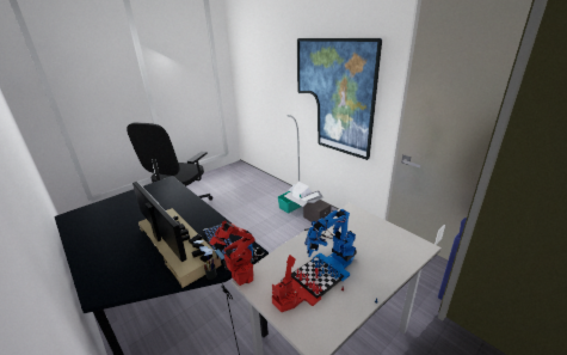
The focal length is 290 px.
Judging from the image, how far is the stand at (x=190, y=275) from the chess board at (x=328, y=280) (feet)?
Around 2.2 ft
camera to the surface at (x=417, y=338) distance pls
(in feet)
Around 6.3 ft
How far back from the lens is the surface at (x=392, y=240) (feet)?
Around 5.4 ft
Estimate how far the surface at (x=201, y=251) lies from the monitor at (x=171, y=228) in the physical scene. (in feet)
Around 0.7 ft
